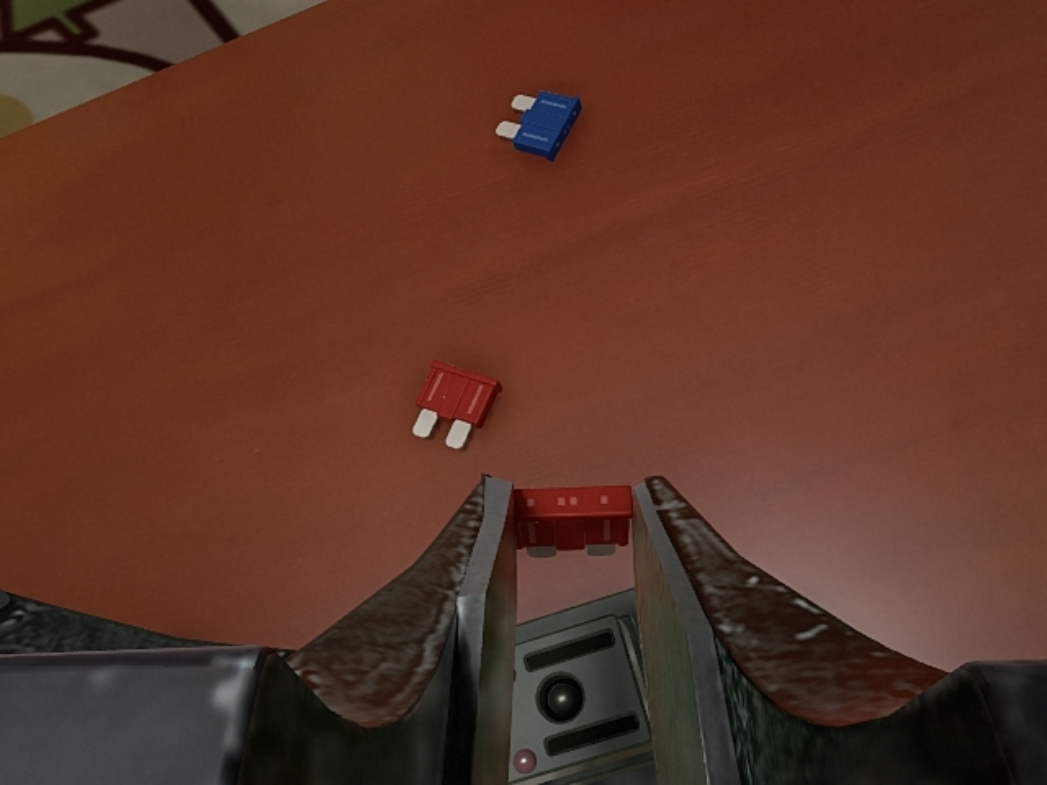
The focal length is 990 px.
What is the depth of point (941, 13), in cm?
26.2
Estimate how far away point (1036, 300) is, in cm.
22.5
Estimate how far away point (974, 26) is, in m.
0.258
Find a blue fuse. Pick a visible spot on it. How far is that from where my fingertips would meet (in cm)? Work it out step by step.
Where the fingertips would meet: pixel (568, 471), depth ≈ 14.4 cm
Blue fuse: pixel (542, 118), depth ≈ 27.6 cm
Ahead = object depth − fingertip depth = 27.6 − 14.4 = 13.2 cm
Right of the fingertips ≈ -0.1 cm
Down from the fingertips ≈ -8.8 cm
Distance = √(ahead² + right² + down²) = √(13.2² + (-0.1)² + (-8.8)²) = 15.9 cm
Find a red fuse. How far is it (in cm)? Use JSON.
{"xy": [535, 525], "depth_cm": 15.1}
